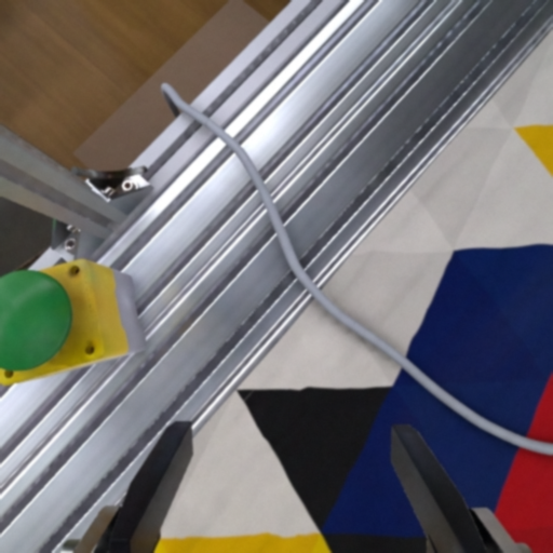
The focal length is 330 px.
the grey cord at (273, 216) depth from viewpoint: 10.3 inches.
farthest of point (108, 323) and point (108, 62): Point (108, 62).
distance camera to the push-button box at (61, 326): 7.7 inches.
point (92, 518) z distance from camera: 10.3 inches.
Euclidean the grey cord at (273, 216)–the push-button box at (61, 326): 6.4 inches.
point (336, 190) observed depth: 11.4 inches.
